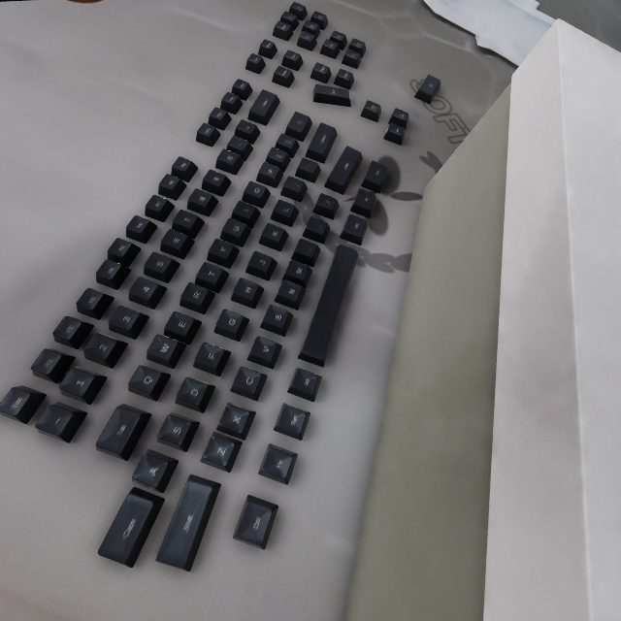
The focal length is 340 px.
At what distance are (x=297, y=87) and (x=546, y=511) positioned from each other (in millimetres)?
368

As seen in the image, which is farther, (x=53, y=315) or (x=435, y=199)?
(x=435, y=199)

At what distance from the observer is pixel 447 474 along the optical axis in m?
0.135

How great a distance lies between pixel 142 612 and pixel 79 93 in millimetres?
364

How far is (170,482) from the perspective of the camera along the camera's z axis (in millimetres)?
182

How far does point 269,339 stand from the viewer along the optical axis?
22.3cm

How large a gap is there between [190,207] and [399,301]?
0.167m

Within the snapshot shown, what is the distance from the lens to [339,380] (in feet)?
0.715

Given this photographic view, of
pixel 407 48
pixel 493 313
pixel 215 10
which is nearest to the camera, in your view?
pixel 493 313

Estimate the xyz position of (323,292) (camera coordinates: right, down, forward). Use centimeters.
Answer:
(0.9, -1.2, 23.4)

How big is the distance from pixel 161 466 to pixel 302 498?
76 mm

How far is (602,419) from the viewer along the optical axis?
9.3 centimetres

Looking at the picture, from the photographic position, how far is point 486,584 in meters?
0.100

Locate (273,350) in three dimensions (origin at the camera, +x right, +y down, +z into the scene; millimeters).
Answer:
(-23, 25, 212)

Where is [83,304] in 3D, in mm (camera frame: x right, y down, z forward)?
(-136, -4, 207)

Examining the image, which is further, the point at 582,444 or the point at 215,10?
the point at 215,10

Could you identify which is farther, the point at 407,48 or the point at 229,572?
the point at 407,48

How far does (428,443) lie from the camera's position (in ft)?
0.509

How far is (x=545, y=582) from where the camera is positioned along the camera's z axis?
85mm

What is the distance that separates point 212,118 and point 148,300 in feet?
0.565

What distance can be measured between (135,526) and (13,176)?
250 mm

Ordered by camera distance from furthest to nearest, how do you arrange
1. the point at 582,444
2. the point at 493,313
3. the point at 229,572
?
the point at 229,572 > the point at 493,313 > the point at 582,444

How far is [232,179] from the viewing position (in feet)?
0.896
